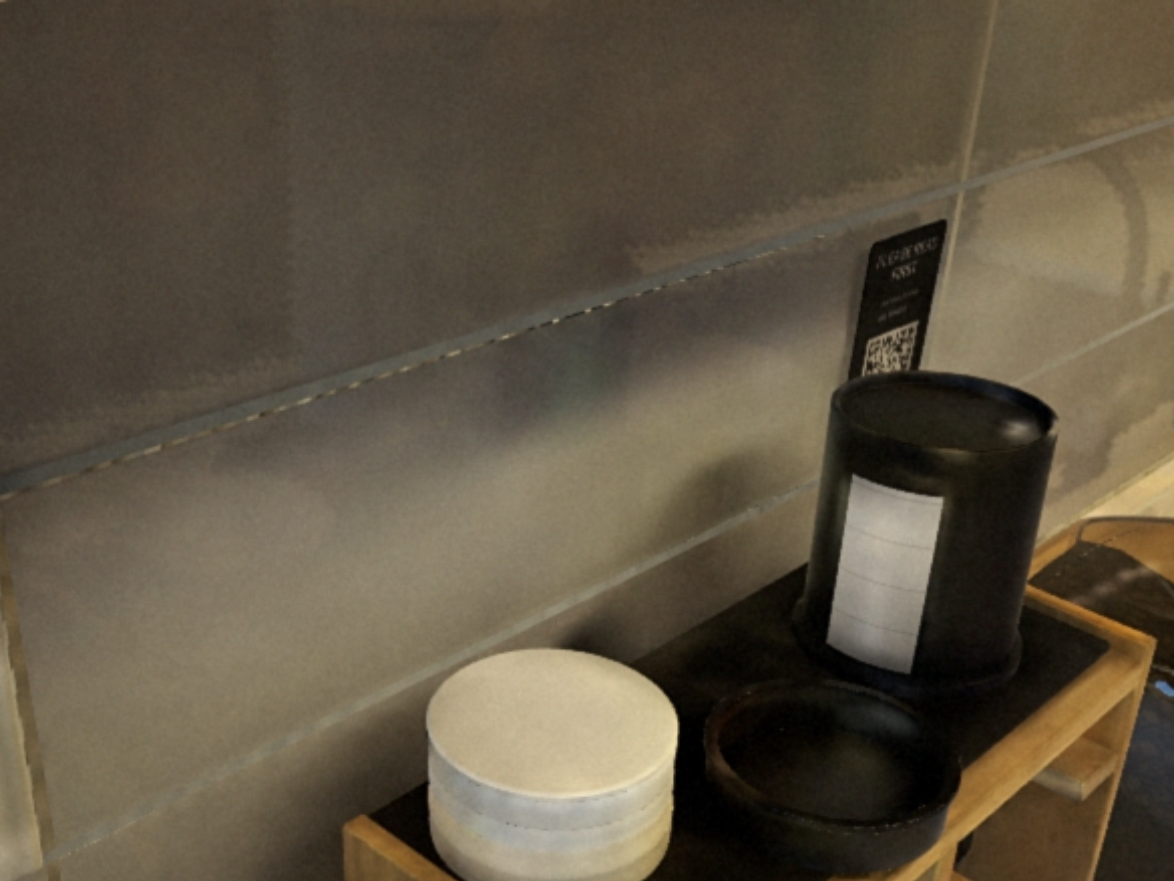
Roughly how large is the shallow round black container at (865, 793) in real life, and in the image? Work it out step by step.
Physical size: about 6.9 cm
Edge pixels: (706, 775), (960, 775)
Apparent size = 960 - 706 = 254 px
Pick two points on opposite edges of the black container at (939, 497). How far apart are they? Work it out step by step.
Physical size: about 6.7 cm
Edge pixels: (814, 515), (1033, 552)
Apparent size = sqrt((1033 - 814)^2 + (552 - 515)^2) = 222 px
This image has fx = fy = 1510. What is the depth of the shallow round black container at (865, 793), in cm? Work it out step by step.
Depth = focal length * physical size / apparent size = 1510 * 6.9 / 254 = 41.0 cm
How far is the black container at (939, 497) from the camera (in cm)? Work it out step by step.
Depth = focal length * physical size / apparent size = 1510 * 6.7 / 222 = 45.6 cm
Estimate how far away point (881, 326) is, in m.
0.572
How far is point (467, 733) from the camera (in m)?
0.387
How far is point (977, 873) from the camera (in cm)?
58.2
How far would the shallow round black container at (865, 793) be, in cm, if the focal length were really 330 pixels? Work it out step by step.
Depth = focal length * physical size / apparent size = 330 * 6.9 / 254 = 9.0 cm
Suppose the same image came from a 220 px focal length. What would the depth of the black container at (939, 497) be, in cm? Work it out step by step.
Depth = focal length * physical size / apparent size = 220 * 6.7 / 222 = 6.6 cm
